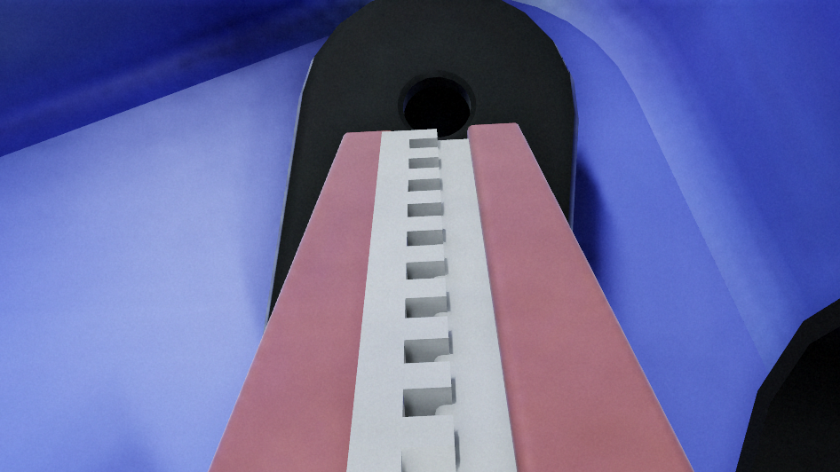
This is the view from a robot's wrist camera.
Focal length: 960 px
From the fingertips, how far forward (along the gripper axis) is the point at (44,392) in centimeters? Number only.
Answer:
1.8
is the point at (227,307) left of the jaws
Answer:
yes
How far does the hand need to go straight ahead to be even with the point at (227,307) in centimeters? Number only.
Answer:
2.3
